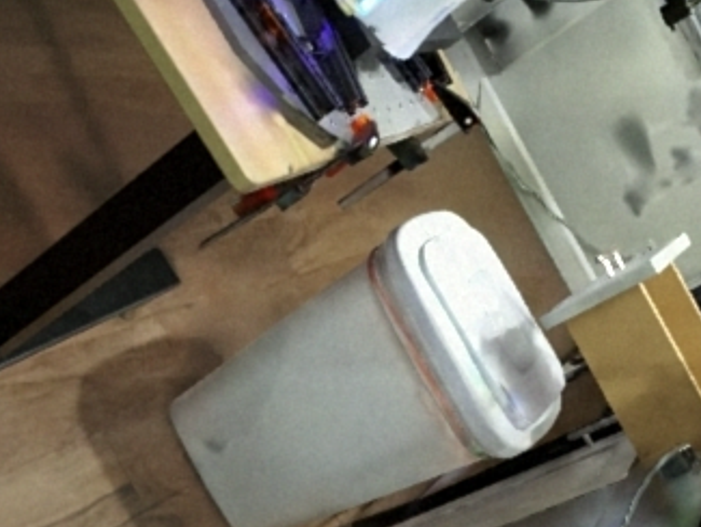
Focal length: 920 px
[INFO] the golden-brown box at <652, 370> depth from viewpoint (centimetres): 119
[INFO] the surface at <458, 322> distance from lens (centimetres): 132
[INFO] distance from the golden-brown box at <652, 370> to the surface at <322, 33> (centimetres): 60
